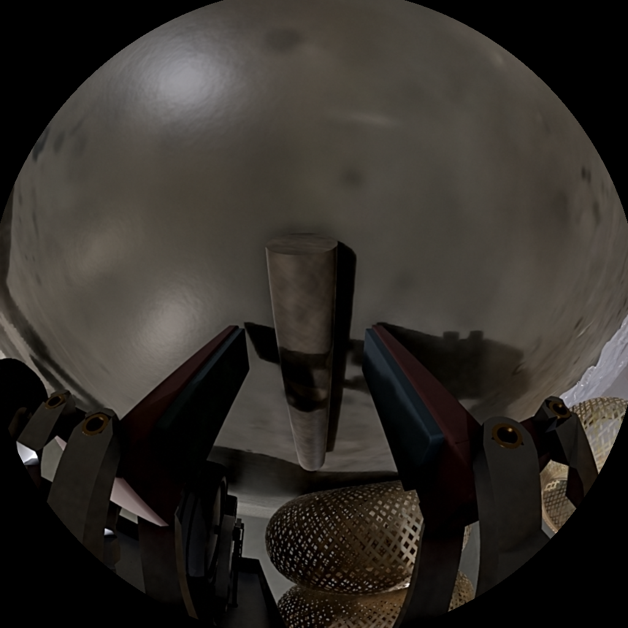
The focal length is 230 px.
### Let me know the depth of the stick at (x=309, y=320). (Unit: centimeters)
6.7

### Would the spot at pixel (x=376, y=257) be more than 4 cm from the camera in this shot?
yes

### What's the distance from my viewpoint to the spot at pixel (x=130, y=275), in centimeters?
8.1

### I'd like the distance from the camera to the spot at pixel (x=568, y=299). (Unit: centimeters)
8.6

